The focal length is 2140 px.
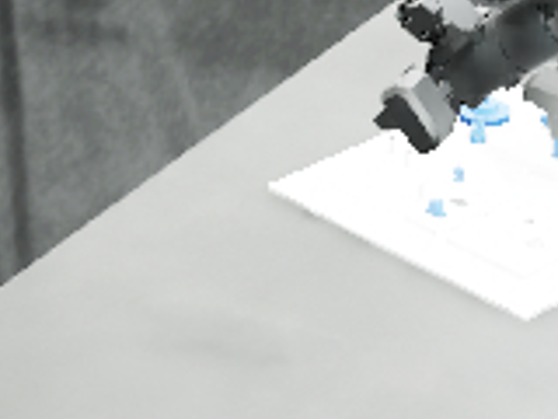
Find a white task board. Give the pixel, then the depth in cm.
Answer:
(531,256), 219.3 cm

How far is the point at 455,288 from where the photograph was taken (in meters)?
2.173

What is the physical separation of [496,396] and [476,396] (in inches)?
0.77

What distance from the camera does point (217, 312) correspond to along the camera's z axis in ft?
7.040

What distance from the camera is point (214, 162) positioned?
7.975 ft

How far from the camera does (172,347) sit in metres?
2.091

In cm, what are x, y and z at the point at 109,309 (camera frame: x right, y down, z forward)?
(-16.8, 9.9, 215.8)

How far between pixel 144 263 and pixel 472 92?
1.879ft

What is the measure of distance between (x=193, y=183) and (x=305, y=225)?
15.9 centimetres

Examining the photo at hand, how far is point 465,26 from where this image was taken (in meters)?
1.759

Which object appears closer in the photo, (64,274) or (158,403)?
(158,403)

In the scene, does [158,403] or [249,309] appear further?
[249,309]

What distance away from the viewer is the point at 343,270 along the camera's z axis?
2.211 m

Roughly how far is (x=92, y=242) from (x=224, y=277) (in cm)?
16.1

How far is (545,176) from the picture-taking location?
92.81 inches

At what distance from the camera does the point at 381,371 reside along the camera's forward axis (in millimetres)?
2041

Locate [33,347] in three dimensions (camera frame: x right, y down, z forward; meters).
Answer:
(-0.236, 0.133, 2.099)
